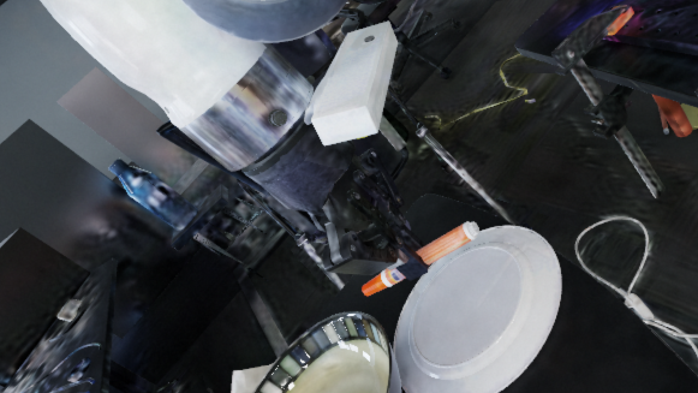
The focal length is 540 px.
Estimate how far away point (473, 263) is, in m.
0.542
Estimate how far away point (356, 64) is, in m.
0.382
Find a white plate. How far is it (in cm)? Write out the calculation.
Pixel: (507, 281)
Edge pixels: (404, 390), (550, 245)
Size in the image = √((550 − 404)² + (390 − 245)²) = 206 px
Actual size ≈ 18.7 cm
Distance from the camera = focal length × actual size ÷ size in the image = 540 × 18.7 ÷ 206 = 49.0 cm
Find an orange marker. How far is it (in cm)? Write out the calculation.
Pixel: (430, 249)
Edge pixels: (422, 258), (478, 225)
Size in the image = √((478 − 422)² + (258 − 225)²) = 65 px
Actual size ≈ 5.7 cm
Distance from the camera = focal length × actual size ÷ size in the image = 540 × 5.7 ÷ 65 = 47.4 cm
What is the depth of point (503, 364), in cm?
44.2
